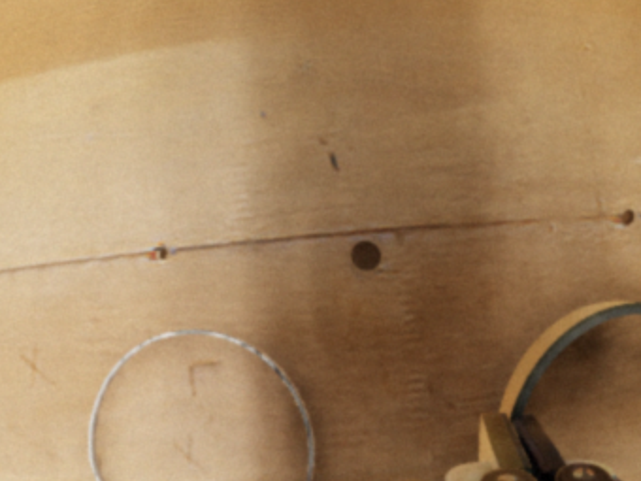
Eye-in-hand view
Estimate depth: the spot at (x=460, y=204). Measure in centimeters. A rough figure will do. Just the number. 20
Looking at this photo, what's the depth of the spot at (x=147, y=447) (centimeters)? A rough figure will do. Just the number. 20
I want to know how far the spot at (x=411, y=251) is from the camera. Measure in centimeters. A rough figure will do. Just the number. 20
